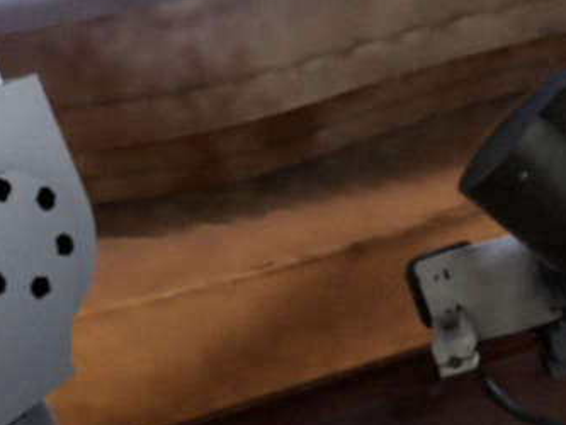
Give the 3D distance separating the spot at (x=147, y=80) and the spot at (x=51, y=243). Tell me briefly. -> Estimated: 51.9 centimeters.
Give the 3D distance separating the spot at (x=464, y=345) and the spot at (x=4, y=131). Tell me briefly. -> Estimated: 26.1 centimeters.
Give the 3D distance separating the spot at (x=189, y=271) and the spot at (x=369, y=0). Tell me briefly. -> Estimated: 32.2 centimeters.
What's the depth of the spot at (x=147, y=80) in this frame? Tell me briefly. -> Roughly 72.5 centimeters.
Guess how far the spot at (x=51, y=243) is from the lens. Tell me briefly. -> It's 22.3 centimeters away.
The spot at (x=464, y=345) or the spot at (x=369, y=0): which one is farther away from the camera? Tell me briefly. -> The spot at (x=369, y=0) is more distant.
How far into the scene is the spot at (x=4, y=131), counting from the camera? Tell me briefly. -> The spot at (x=4, y=131) sits about 22.2 centimeters away.
Which has more distance from the camera: the spot at (x=189, y=271) or the spot at (x=536, y=106)? Tell me briefly. -> Probably the spot at (x=189, y=271).
